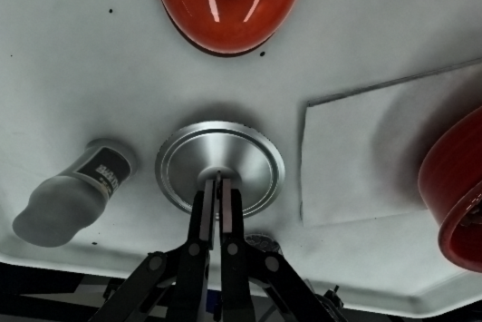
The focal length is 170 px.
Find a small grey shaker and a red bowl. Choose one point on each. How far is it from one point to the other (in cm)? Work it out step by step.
Small grey shaker: at (74, 209), depth ≈ 9.9 cm
Red bowl: at (465, 163), depth ≈ 10.6 cm
Gap across the image ≈ 23.6 cm
Depth gap = 10.6 − 9.9 = 0.7 cm
Total distance = √(gap across the image² + depth gap²) = √(23.6² + 0.7²) = 23.6 cm
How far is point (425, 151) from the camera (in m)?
0.143
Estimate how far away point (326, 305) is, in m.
0.152
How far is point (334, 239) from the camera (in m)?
0.215
